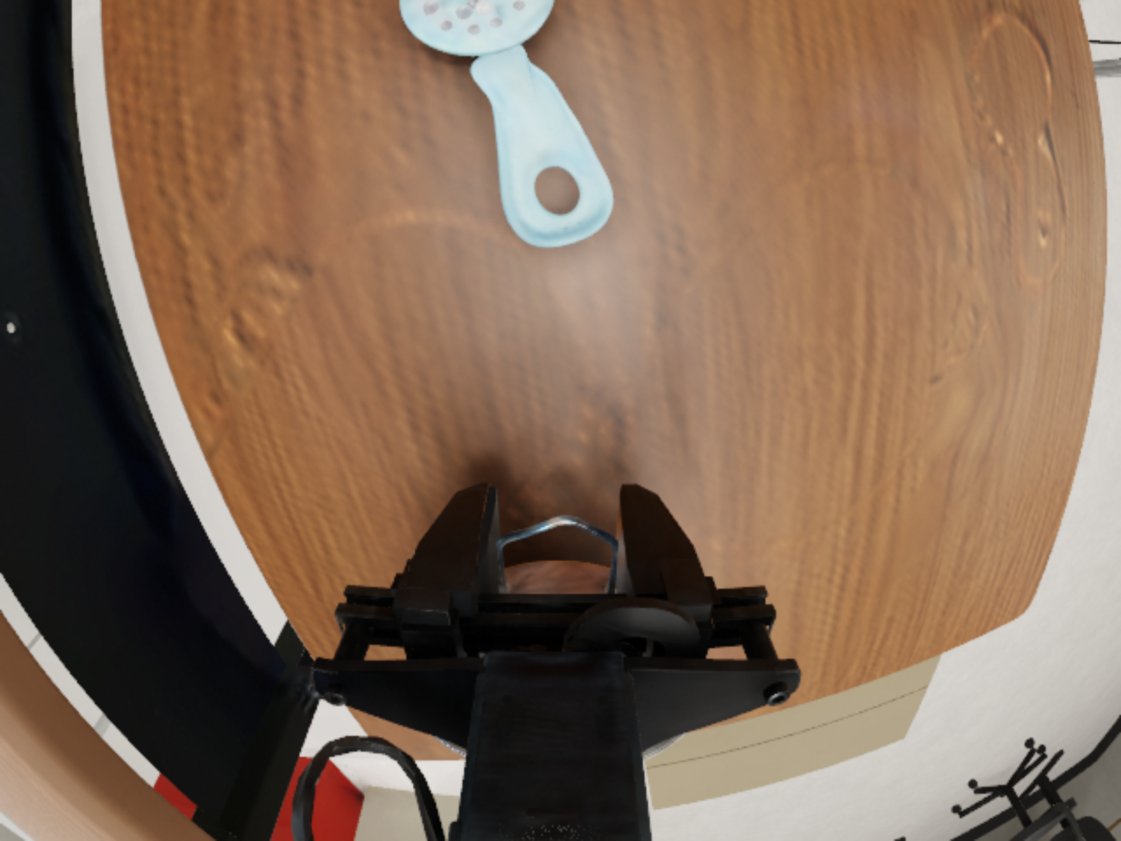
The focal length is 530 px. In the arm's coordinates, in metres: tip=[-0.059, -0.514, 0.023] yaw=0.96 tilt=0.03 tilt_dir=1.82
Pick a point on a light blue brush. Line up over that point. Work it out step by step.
Light blue brush: pixel (519, 97)
Where the gripper would land: (556, 476)
Gap right in the image ≈ -0.010 m
Gap up in the image ≈ 0.117 m
Image right, in the arm's axes = (cos(yaw), sin(yaw)) = (cos(0.96), sin(0.96)) = (0.574, 0.819)
Image up, in the arm's axes = (-sin(yaw), cos(yaw)) = (-0.819, 0.574)
Move = gap right × image right + gap up × image up = -0.010 × (0.574, 0.819) + 0.117 × (-0.819, 0.574) = (-0.102, 0.059) m
Target = tip + move = (-0.059, -0.514) + (-0.102, 0.059) = (-0.161, -0.455) m
Distance to move = √((-0.102)² + 0.059²) = 0.118 m
Already lined up (within 0.02 m)? 0.118 ≥ 0.02, so no
